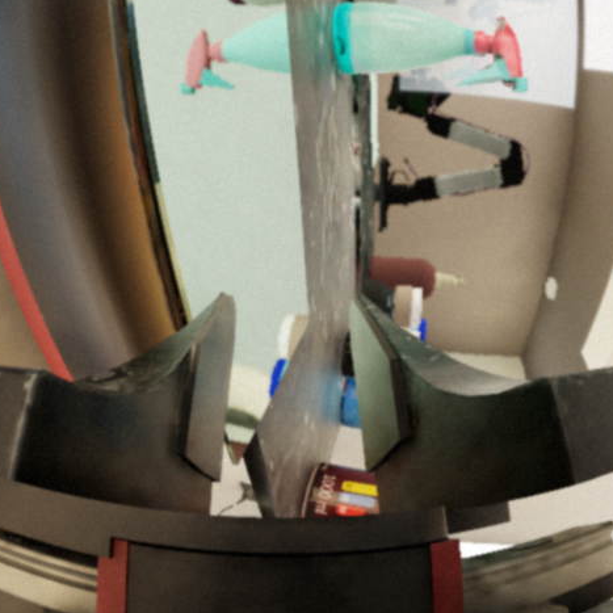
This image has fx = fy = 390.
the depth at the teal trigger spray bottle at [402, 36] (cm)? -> about 32.0 cm
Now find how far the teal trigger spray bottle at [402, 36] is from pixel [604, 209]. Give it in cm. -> about 39.0 cm
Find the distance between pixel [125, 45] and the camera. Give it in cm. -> about 13.5 cm
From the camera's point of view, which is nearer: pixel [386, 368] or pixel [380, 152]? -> pixel [386, 368]
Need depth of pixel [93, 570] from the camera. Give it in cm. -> about 2.9 cm
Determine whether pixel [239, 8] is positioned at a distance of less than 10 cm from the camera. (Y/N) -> N
